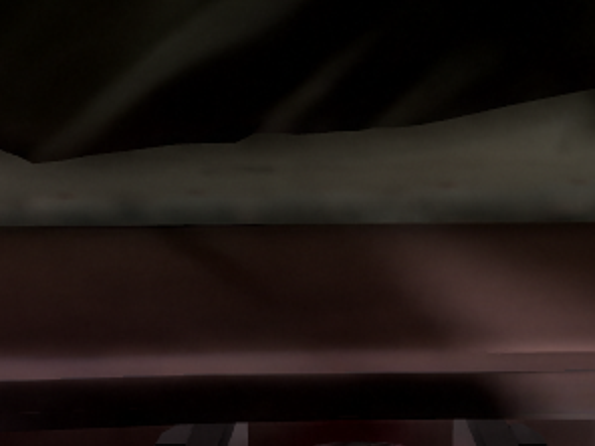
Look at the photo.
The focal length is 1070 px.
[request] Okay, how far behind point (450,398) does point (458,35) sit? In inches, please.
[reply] 1.2
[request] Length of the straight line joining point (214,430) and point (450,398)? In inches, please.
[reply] 1.9
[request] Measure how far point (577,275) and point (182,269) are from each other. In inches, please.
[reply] 2.6
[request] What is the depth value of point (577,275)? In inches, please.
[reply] 7.0
